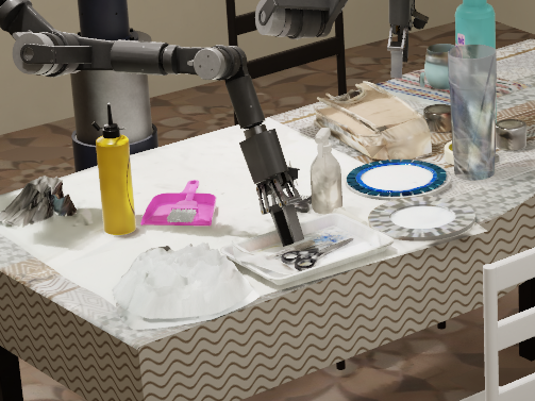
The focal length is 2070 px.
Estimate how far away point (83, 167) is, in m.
4.30
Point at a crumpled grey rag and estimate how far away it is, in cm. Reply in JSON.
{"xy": [33, 199], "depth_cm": 395.7}
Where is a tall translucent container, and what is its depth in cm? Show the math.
Location: (478, 151)
Edges: (472, 44), (472, 180)
Size in the image = 180 - 44 = 136 px
Actual size ~ 26.3 cm
Depth = focal length * actual size / size in the image = 2070 * 26.3 / 136 = 400.3 cm
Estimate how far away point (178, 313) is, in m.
3.50
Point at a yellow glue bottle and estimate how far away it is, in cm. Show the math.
Location: (111, 187)
Edges: (111, 138), (120, 234)
Size in the image = sqrt((120 - 111)**2 + (234 - 138)**2) = 96 px
Actual size ~ 18.7 cm
Depth = focal length * actual size / size in the image = 2070 * 18.7 / 96 = 403.2 cm
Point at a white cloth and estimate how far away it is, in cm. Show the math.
Location: (151, 287)
Edges: (112, 287), (243, 275)
Size in the image = sqrt((243 - 112)**2 + (287 - 275)**2) = 132 px
Actual size ~ 23.1 cm
Depth = focal length * actual size / size in the image = 2070 * 23.1 / 132 = 362.2 cm
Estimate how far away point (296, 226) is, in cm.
372.3
